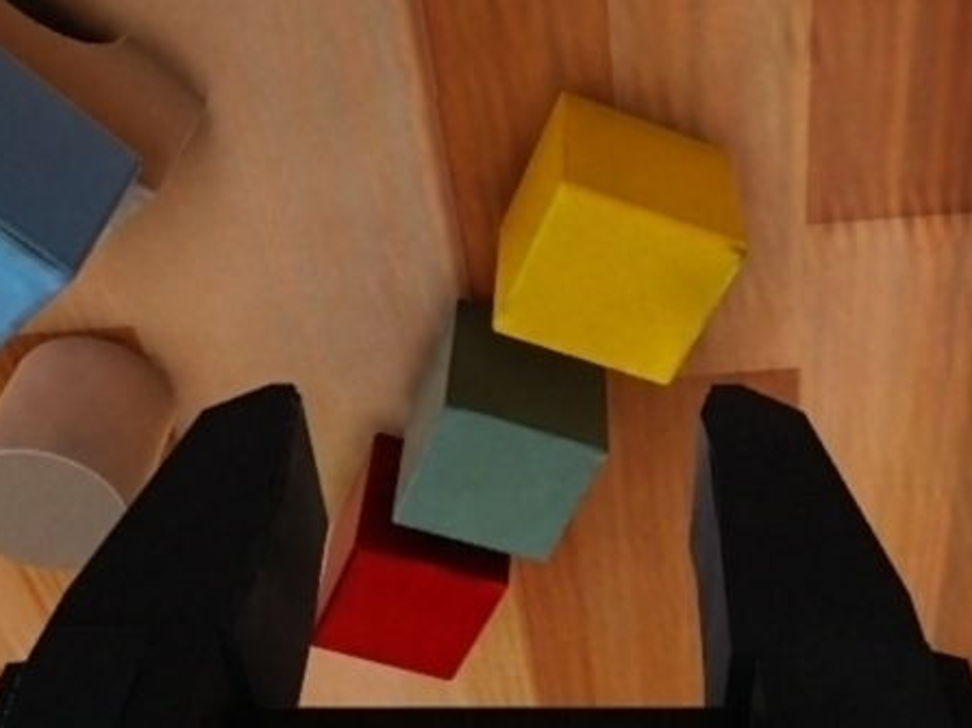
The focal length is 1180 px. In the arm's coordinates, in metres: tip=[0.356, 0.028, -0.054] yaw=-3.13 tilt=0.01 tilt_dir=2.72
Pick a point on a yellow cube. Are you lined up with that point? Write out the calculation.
Yellow cube: pixel (599, 216)
Where the gripper would land: (518, 276)
Gap right in the picture ≈ 0.011 m
Gap up in the picture ≈ 0.011 m
Picture right, in the arm's axes = (cos(yaw), sin(yaw)) = (cos(-3.13), sin(-3.13)) = (-1.000, -0.012)
Picture up, in the arm's axes = (-sin(yaw), cos(yaw)) = (0.012, -1.000)
Move = gap right * picture right + gap up * picture up = 0.011 * (-1.000, -0.012) + 0.011 * (0.012, -1.000) = (-0.011, -0.011) m
New position = tip + move = (0.356, 0.028) + (-0.011, -0.011) = (0.345, 0.017) m
Distance to move = sqrt((-0.011)^2 + (-0.011)^2) = 0.016 m
Lined up (within 0.02 m)? 0.016 < 0.02, so yes
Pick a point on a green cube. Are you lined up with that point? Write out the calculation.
Green cube: pixel (475, 481)
Where the gripper would land: (518, 276)
Gap right in the picture ≈ -0.008 m
Gap up in the picture ≈ -0.042 m
Picture right, in the arm's axes = (cos(yaw), sin(yaw)) = (cos(-3.13), sin(-3.13)) = (-1.000, -0.012)
Picture up, in the arm's axes = (-sin(yaw), cos(yaw)) = (0.012, -1.000)
Move = gap right * picture right + gap up * picture up = -0.008 * (-1.000, -0.012) + (-0.042) * (0.012, -1.000) = (0.007, 0.042) m
New position = tip + move = (0.356, 0.028) + (0.007, 0.042) = (0.363, 0.070) m
Distance to move = sqrt(0.007^2 + 0.042^2) = 0.043 m
Lined up (within 0.02 m)? 0.043 >= 0.02, so no
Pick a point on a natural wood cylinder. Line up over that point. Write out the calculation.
Natural wood cylinder: pixel (68, 481)
Where the gripper would land: (518, 276)
Gap right in the picture ≈ -0.074 m
Gap up in the picture ≈ -0.039 m
Picture right, in the arm's axes = (cos(yaw), sin(yaw)) = (cos(-3.13), sin(-3.13)) = (-1.000, -0.012)
Picture up, in the arm's axes = (-sin(yaw), cos(yaw)) = (0.012, -1.000)
Move = gap right * picture right + gap up * picture up = -0.074 * (-1.000, -0.012) + (-0.039) * (0.012, -1.000) = (0.074, 0.040) m
New position = tip + move = (0.356, 0.028) + (0.074, 0.040) = (0.430, 0.068) m
Distance to move = sqrt(0.074^2 + 0.040^2) = 0.084 m
Lined up before moving (within 0.02 m)? 0.084 >= 0.02, so no
